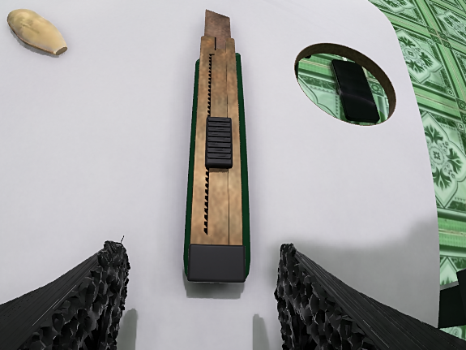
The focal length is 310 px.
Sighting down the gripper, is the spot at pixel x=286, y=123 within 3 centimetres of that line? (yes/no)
No.

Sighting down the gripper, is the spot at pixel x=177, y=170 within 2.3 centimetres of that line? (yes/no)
Yes.

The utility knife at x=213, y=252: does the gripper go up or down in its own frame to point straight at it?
Down.

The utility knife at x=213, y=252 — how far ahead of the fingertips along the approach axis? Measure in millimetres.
Roughly 21 millimetres.

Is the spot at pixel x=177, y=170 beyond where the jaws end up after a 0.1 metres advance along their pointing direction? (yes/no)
No.

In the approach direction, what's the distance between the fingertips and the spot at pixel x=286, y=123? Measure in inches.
Roughly 3.6 inches.

